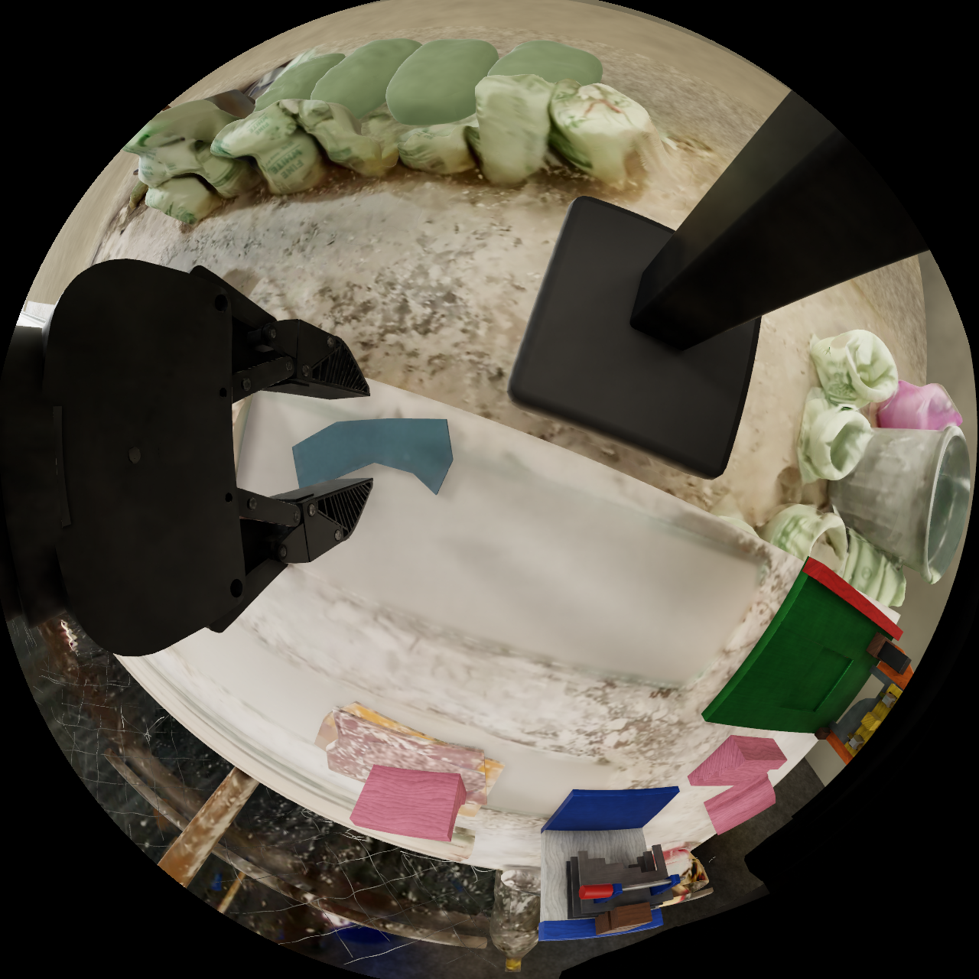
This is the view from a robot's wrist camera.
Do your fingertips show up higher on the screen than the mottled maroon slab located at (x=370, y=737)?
yes

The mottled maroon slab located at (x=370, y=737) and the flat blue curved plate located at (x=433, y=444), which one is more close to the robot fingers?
the flat blue curved plate

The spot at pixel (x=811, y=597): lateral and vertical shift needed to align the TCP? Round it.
right by 14 inches, then down by 4 inches

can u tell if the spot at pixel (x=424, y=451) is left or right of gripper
right

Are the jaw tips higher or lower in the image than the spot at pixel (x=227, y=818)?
higher

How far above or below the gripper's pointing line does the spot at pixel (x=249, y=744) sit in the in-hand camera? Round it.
down by 14 inches

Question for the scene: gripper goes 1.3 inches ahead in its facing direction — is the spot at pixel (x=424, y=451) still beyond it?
no

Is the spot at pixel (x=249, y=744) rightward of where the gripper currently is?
no

